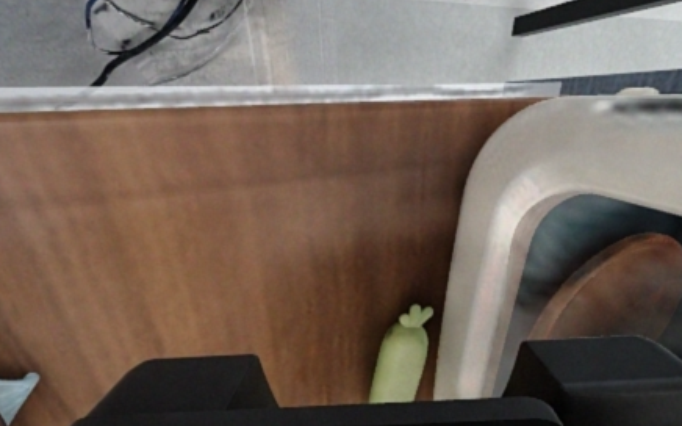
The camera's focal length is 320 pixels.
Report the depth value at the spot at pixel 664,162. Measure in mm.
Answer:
Maybe 62 mm.
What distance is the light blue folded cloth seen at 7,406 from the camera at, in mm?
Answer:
Approximately 97 mm.
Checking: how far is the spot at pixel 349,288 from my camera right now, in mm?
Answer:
Maybe 128 mm.
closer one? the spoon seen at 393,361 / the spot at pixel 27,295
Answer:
The spot at pixel 27,295.
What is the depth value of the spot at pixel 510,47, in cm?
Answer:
86.9 cm from the camera.
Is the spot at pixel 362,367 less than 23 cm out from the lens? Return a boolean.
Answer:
True
